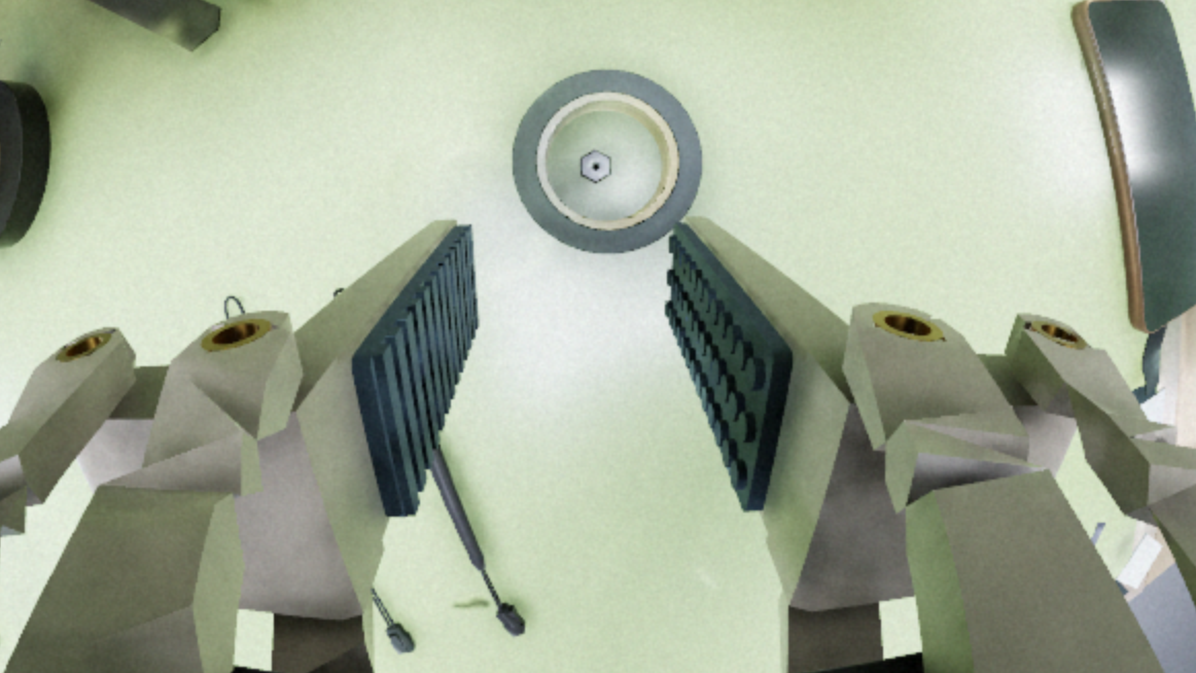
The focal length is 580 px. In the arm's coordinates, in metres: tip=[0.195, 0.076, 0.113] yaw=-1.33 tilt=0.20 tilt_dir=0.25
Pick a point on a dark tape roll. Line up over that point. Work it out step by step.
Dark tape roll: pixel (573, 233)
Going straight down, the gripper lands at: (571, 247)
Gap right in the image ≈ 0.000 m
Gap up in the image ≈ 0.005 m
Image right, in the arm's axes = (cos(yaw), sin(yaw)) = (cos(-1.33), sin(-1.33)) = (0.238, -0.971)
Image up, in the arm's axes = (-sin(yaw), cos(yaw)) = (0.971, 0.238)
Move = gap right * image right + gap up * image up = 0.000 * (0.238, -0.971) + 0.005 * (0.971, 0.238) = (0.005, 0.001) m
New position = tip + move = (0.195, 0.076) + (0.005, 0.001) = (0.200, 0.077) m
Distance to move = sqrt(0.005^2 + 0.001^2) = 0.005 m
Lined up before moving (within 0.02 m)? 0.005 < 0.02, so yes
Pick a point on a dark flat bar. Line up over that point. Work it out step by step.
Dark flat bar: pixel (202, 21)
Going straight down, the gripper lands at: (571, 247)
Gap right in the image ≈ -0.139 m
Gap up in the image ≈ 0.099 m
Image right, in the arm's axes = (cos(yaw), sin(yaw)) = (cos(-1.33), sin(-1.33)) = (0.238, -0.971)
Image up, in the arm's axes = (-sin(yaw), cos(yaw)) = (0.971, 0.238)
Move = gap right * image right + gap up * image up = -0.139 * (0.238, -0.971) + 0.099 * (0.971, 0.238) = (0.063, 0.159) m
New position = tip + move = (0.195, 0.076) + (0.063, 0.159) = (0.258, 0.235) m
Distance to move = sqrt(0.063^2 + 0.159^2) = 0.171 m
Lined up before moving (within 0.02 m)? 0.171 >= 0.02, so no
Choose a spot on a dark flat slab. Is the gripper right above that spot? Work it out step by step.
Dark flat slab: pixel (1141, 138)
Going straight down, the gripper lands at: (571, 247)
Gap right in the image ≈ 0.259 m
Gap up in the image ≈ 0.072 m
Image right, in the arm's axes = (cos(yaw), sin(yaw)) = (cos(-1.33), sin(-1.33)) = (0.238, -0.971)
Image up, in the arm's axes = (-sin(yaw), cos(yaw)) = (0.971, 0.238)
Move = gap right * image right + gap up * image up = 0.259 * (0.238, -0.971) + 0.072 * (0.971, 0.238) = (0.132, -0.234) m
New position = tip + move = (0.195, 0.076) + (0.132, -0.234) = (0.327, -0.158) m
Distance to move = sqrt(0.132^2 + (-0.234)^2) = 0.269 m
Lined up (within 0.02 m)? 0.269 >= 0.02, so no
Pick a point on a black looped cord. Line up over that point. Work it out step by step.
Black looped cord: pixel (511, 612)
Going straight down, the gripper lands at: (571, 247)
Gap right in the image ≈ -0.027 m
Gap up in the image ≈ -0.141 m
Image right, in the arm's axes = (cos(yaw), sin(yaw)) = (cos(-1.33), sin(-1.33)) = (0.238, -0.971)
Image up, in the arm's axes = (-sin(yaw), cos(yaw)) = (0.971, 0.238)
Move = gap right * image right + gap up * image up = -0.027 * (0.238, -0.971) + (-0.141) * (0.971, 0.238) = (-0.143, -0.007) m
New position = tip + move = (0.195, 0.076) + (-0.143, -0.007) = (0.052, 0.069) m
Distance to move = sqrt((-0.143)^2 + (-0.007)^2) = 0.143 m
Lined up before moving (within 0.02 m)? 0.143 >= 0.02, so no
